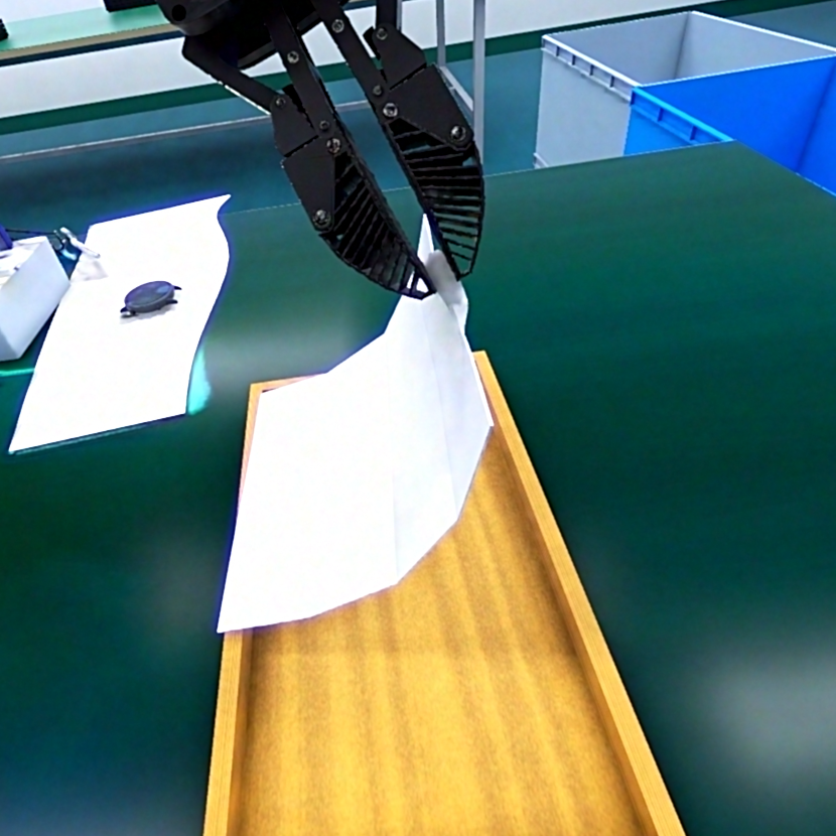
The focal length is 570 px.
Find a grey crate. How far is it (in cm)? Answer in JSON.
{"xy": [579, 113], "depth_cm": 147.6}
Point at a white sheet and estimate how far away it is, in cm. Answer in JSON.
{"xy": [100, 393], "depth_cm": 44.6}
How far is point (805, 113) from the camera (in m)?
1.219
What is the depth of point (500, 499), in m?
0.314
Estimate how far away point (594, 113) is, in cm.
139.2
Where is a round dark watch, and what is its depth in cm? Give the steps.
Position in the image: (141, 297)
Edges: (124, 303), (182, 288)
Apparent span = sqrt((182 - 124)**2 + (303 - 288)**2) = 60 px
Actual span ~ 5.4 cm
Depth = focal length * actual span / apparent span = 570 * 5.4 / 60 = 51.3 cm
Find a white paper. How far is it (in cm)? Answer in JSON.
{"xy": [343, 538], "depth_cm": 26.2}
